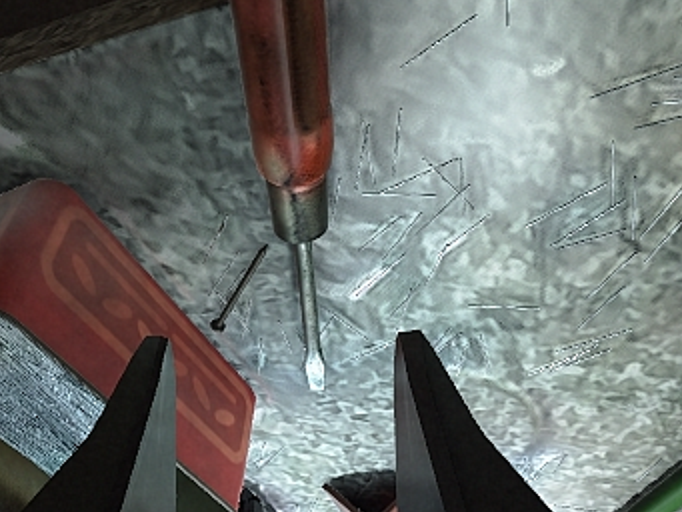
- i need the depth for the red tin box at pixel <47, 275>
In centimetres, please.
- 18.0 centimetres.
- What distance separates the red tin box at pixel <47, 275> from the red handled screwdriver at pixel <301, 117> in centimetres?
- 8.0 centimetres.
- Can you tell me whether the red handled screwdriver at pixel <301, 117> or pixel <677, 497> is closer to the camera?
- The red handled screwdriver at pixel <301, 117>.
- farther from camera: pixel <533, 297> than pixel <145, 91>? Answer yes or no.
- Yes.
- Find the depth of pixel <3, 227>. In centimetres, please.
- 18.4 centimetres.
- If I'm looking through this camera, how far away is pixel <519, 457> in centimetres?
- 29.4 centimetres.
